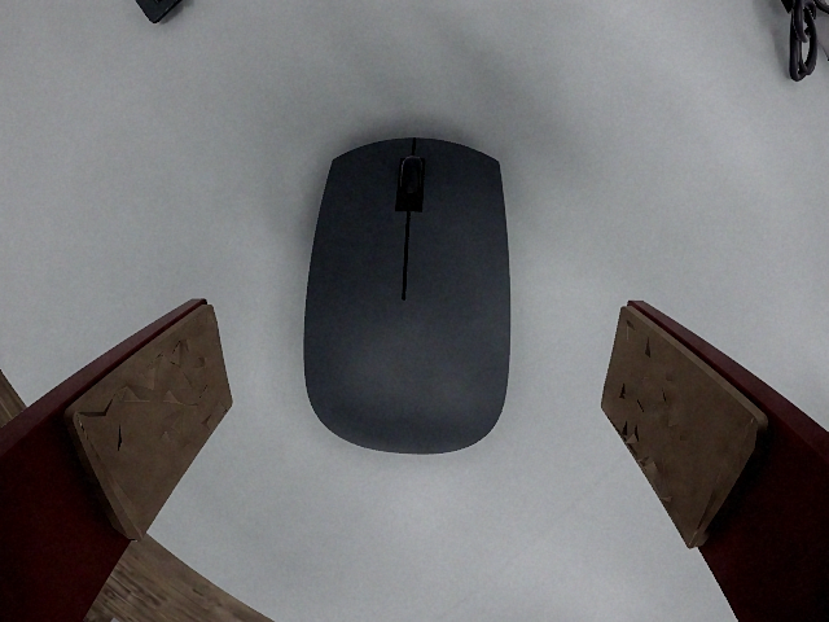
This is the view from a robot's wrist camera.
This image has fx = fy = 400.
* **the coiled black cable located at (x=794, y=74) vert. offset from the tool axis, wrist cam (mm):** 121 up
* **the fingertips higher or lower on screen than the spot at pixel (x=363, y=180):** lower
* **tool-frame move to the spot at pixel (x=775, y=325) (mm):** 193 right, 26 down, 79 forward
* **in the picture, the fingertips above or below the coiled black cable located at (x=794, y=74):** below
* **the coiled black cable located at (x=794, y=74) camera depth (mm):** 125
